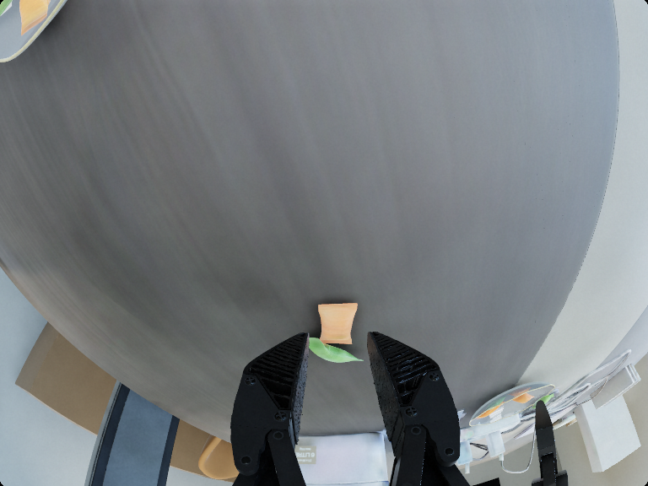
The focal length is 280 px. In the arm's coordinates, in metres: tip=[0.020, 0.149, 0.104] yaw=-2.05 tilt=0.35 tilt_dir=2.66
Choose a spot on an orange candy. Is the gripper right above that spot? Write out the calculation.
Orange candy: at (337, 319)
Spot straight below the gripper: (337, 321)
Error right in the image ≈ -0.001 m
Error up in the image ≈ 0.002 m
Image right, in the arm's axes = (cos(yaw), sin(yaw)) = (cos(-2.05), sin(-2.05)) = (-0.461, -0.887)
Image up, in the arm's axes = (-sin(yaw), cos(yaw)) = (0.887, -0.461)
Move = error right × image right + error up × image up = -0.001 × (-0.461, -0.887) + 0.002 × (0.887, -0.461) = (0.002, 0.000) m
Target = tip + move = (0.020, 0.149) + (0.002, 0.000) = (0.022, 0.149) m
Length of the move = √(0.002² + 0.000²) = 0.002 m
Lined up (within 0.02 m)? 0.002 < 0.02, so yes
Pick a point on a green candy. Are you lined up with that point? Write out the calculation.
Green candy: at (330, 351)
Spot straight below the gripper: (337, 321)
Error right in the image ≈ -0.004 m
Error up in the image ≈ -0.030 m
Image right, in the arm's axes = (cos(yaw), sin(yaw)) = (cos(-2.05), sin(-2.05)) = (-0.461, -0.887)
Image up, in the arm's axes = (-sin(yaw), cos(yaw)) = (0.887, -0.461)
Move = error right × image right + error up × image up = -0.004 × (-0.461, -0.887) + (-0.030) × (0.887, -0.461) = (-0.025, 0.017) m
Target = tip + move = (0.020, 0.149) + (-0.025, 0.017) = (-0.005, 0.166) m
Length of the move = √((-0.025)² + 0.017²) = 0.030 m
Lined up (within 0.02 m)? 0.030 ≥ 0.02, so no
